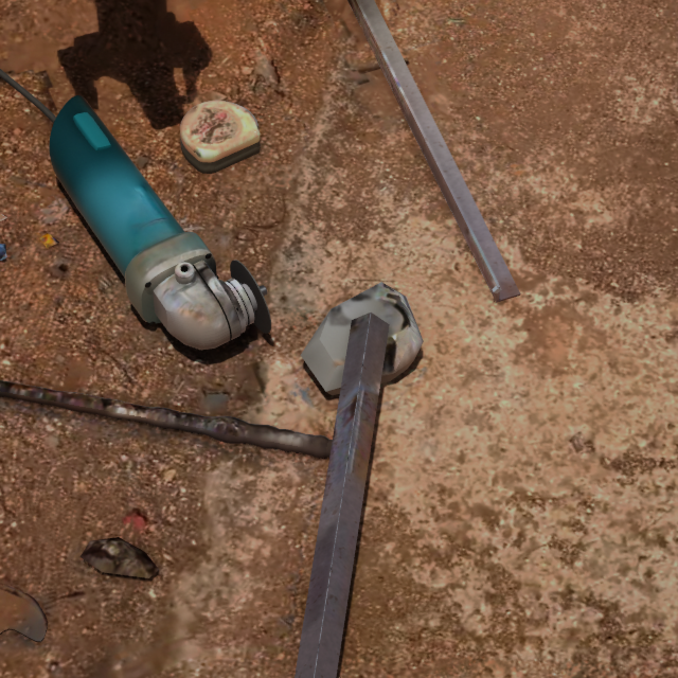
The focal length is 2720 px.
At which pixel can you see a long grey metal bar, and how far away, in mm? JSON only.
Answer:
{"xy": [369, 367], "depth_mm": 2356}

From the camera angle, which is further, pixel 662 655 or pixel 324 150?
pixel 324 150

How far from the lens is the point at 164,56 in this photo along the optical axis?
2.615 meters

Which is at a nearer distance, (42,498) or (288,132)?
(42,498)

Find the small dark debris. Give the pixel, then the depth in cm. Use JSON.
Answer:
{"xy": [136, 564], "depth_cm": 229.5}

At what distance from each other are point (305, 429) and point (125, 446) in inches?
6.22

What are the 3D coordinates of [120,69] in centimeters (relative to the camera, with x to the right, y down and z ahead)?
(-21.0, -25.8, 260.5)

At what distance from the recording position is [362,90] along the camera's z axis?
2595 millimetres

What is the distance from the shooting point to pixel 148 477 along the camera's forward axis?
2.352 meters

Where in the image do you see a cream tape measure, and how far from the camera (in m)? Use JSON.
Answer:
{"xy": [212, 135], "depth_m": 2.526}

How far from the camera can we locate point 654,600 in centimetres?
229.2

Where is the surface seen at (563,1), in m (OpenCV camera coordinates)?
(0.219, -0.330, 2.660)

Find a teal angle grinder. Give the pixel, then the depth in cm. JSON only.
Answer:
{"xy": [182, 285], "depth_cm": 238.2}

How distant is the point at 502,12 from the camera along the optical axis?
265.2 cm

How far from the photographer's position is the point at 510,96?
259.3cm

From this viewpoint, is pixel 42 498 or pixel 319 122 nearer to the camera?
pixel 42 498

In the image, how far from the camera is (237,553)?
7.584ft

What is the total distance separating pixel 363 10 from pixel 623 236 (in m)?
0.358

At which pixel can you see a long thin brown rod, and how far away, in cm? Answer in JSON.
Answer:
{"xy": [237, 430], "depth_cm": 236.1}

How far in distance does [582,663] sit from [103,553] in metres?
0.413

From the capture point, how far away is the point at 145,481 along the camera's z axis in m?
2.350

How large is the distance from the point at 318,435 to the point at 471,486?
0.140 metres
